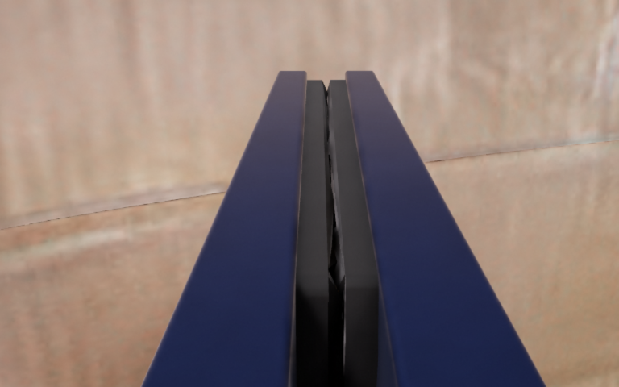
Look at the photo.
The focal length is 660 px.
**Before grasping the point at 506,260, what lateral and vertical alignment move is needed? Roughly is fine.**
5 centimetres right; 6 centimetres down

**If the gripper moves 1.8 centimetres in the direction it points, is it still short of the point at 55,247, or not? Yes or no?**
yes

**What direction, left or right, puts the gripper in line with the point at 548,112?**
right

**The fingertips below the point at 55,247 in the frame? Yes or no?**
no

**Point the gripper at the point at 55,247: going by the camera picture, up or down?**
down

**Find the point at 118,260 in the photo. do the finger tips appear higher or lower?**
higher

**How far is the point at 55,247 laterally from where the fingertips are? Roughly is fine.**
6 centimetres left

